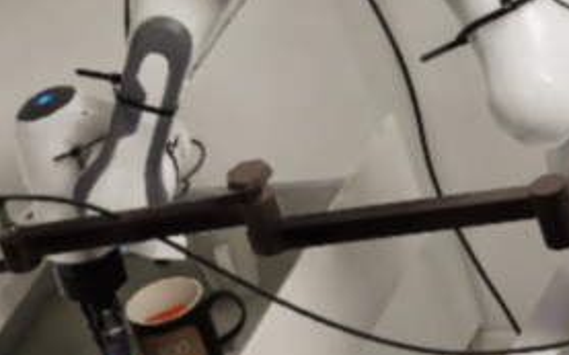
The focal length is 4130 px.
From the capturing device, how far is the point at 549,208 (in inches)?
132.17

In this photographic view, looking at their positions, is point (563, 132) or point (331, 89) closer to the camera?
point (563, 132)

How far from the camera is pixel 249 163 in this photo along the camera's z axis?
3441 millimetres

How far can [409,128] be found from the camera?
5463 mm

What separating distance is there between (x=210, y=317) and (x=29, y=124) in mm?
412

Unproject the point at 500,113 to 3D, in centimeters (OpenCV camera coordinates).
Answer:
(21.2, -6.3, 406.6)

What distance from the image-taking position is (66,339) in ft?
15.677

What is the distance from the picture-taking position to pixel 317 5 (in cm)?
524.2

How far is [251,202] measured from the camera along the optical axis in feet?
11.254

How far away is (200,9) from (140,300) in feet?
1.847

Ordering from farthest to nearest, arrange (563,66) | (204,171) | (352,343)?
(204,171) → (352,343) → (563,66)

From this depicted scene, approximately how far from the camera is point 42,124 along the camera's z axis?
4.300 metres

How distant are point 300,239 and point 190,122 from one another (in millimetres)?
1494

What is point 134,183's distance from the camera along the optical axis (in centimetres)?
421.8

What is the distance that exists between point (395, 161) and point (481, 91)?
723 mm

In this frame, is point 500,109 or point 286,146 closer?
point 500,109

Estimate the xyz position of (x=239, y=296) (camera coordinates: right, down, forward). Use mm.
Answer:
(-50, 133, 4607)
